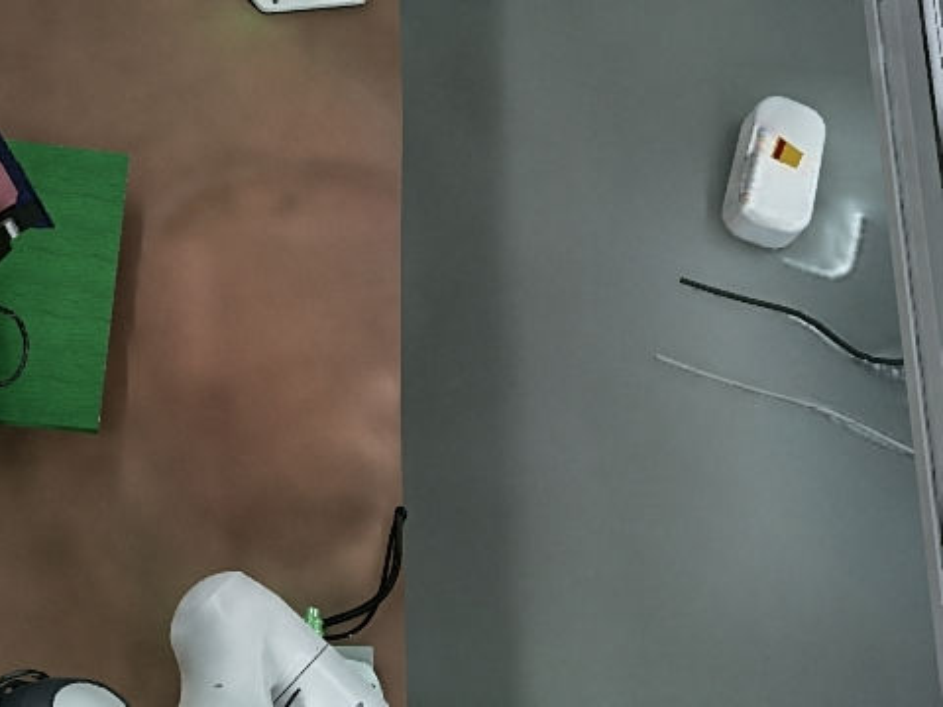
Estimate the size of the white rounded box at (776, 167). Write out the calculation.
Physical size ~ 29.3 cm
Edge pixels: (759, 245), (792, 100)
Size in pixels = sqrt((792 - 759)**2 + (245 - 100)**2) = 149 px
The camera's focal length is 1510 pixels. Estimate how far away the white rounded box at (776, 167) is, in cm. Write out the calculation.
Distance = focal length * physical size / size in pixels = 1510 * 29.3 / 149 = 296.9 cm
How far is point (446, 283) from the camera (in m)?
2.767
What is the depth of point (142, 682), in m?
1.733
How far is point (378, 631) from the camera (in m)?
1.792
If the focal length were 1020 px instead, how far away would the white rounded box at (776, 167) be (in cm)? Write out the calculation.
Distance = focal length * physical size / size in pixels = 1020 * 29.3 / 149 = 200.6 cm
